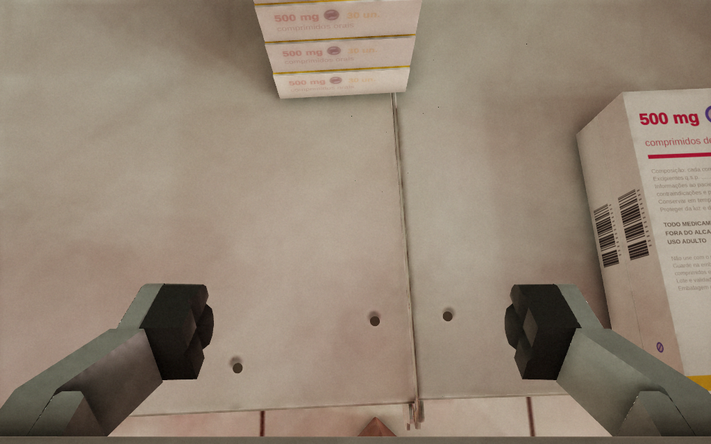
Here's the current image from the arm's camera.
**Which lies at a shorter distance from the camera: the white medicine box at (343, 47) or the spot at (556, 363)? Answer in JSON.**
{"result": "spot at (556, 363)"}

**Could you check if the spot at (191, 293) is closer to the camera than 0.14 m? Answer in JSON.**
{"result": true}

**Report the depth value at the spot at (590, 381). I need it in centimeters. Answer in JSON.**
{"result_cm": 9.9}

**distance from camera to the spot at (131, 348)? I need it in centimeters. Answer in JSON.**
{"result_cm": 9.7}

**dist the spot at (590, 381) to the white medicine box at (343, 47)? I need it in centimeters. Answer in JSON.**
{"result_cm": 17.2}

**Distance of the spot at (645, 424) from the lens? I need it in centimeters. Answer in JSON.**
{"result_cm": 8.0}

